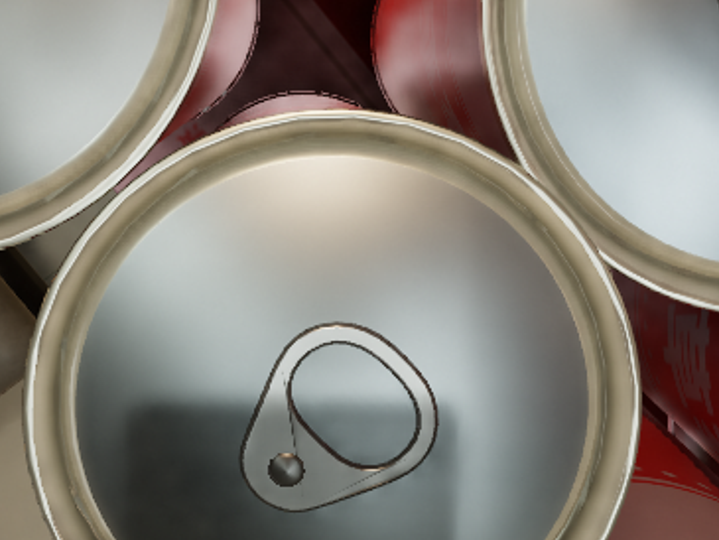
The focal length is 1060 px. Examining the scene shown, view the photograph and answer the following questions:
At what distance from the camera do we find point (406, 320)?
0.448ft

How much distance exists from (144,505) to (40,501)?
0.013 metres

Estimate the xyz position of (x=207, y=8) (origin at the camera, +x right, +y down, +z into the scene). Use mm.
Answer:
(-18, -31, 127)

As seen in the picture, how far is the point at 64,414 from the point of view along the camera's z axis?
14.0 cm

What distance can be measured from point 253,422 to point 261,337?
1.1cm

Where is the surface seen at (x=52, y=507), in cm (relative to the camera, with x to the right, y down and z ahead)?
(-4.0, 3.1, 13.7)

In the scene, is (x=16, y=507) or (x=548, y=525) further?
(x=16, y=507)

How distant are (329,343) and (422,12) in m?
0.093

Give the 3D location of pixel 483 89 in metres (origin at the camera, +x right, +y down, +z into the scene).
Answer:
(0.017, -0.024, 0.145)

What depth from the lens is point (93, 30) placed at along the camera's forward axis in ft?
0.423

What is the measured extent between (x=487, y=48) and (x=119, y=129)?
4.7 cm

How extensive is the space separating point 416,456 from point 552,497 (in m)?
0.021

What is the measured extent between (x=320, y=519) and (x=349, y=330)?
26 mm

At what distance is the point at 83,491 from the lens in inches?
5.54

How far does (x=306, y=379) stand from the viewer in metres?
0.136

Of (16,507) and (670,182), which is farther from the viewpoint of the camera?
(16,507)

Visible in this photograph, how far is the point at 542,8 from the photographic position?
13.4 centimetres

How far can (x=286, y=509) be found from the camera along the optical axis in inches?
5.45

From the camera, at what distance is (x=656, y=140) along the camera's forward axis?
13.7cm

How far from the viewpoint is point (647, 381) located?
249 mm
